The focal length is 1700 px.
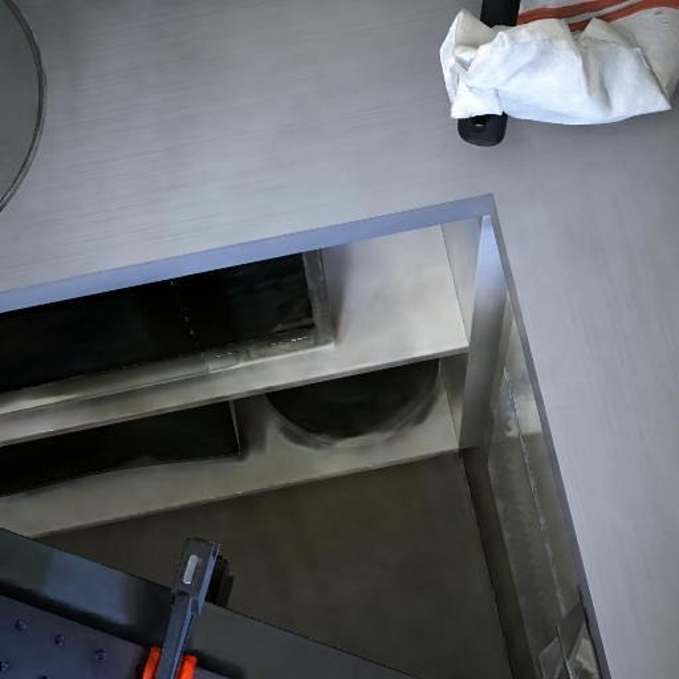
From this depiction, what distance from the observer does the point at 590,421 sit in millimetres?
1097

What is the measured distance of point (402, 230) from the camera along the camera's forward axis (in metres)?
1.181

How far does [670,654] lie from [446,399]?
892mm

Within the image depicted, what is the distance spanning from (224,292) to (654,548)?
44.1cm

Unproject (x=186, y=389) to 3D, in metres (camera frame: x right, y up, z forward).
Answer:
(-0.140, -0.045, 1.554)

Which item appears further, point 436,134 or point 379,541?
point 379,541

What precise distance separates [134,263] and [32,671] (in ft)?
0.958

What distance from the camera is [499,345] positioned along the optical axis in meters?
1.569

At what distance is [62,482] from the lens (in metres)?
1.903

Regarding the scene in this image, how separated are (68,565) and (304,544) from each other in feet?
3.310

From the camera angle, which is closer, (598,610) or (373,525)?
(598,610)

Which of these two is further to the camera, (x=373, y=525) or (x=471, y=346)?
(x=373, y=525)

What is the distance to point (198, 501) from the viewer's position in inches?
75.18

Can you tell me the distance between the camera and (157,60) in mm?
1189

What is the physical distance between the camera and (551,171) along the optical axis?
115.1 cm

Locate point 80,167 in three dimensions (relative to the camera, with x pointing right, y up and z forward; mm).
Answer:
(-178, 118, 1167)

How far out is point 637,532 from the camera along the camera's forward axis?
1.074 metres

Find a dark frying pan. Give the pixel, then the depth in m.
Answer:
(493, 125), 1.066 m
